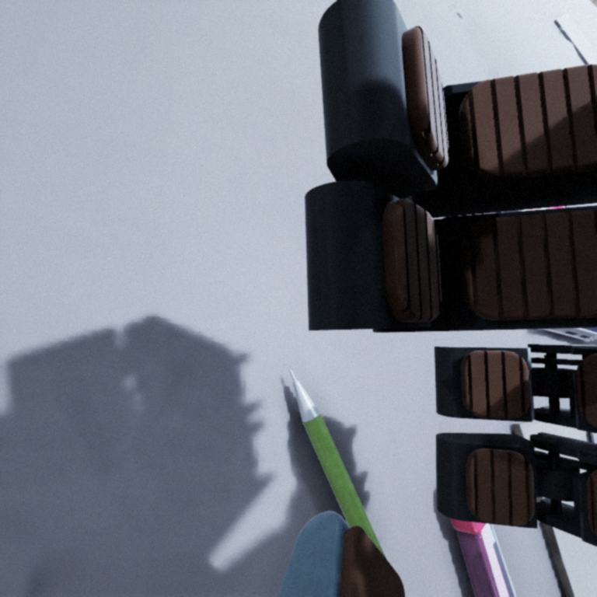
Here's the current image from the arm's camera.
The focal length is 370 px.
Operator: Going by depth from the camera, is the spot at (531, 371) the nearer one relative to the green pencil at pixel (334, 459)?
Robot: yep
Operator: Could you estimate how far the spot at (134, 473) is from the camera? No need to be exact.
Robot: In camera coordinates, the spot at (134, 473) has a depth of 11 cm.
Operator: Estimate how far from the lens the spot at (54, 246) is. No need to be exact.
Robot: The distance between the lens and the spot at (54, 246) is 12 cm.
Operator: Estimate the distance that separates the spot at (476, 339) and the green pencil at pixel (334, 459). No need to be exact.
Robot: The real-world distance between the spot at (476, 339) and the green pencil at pixel (334, 459) is approximately 12 cm.
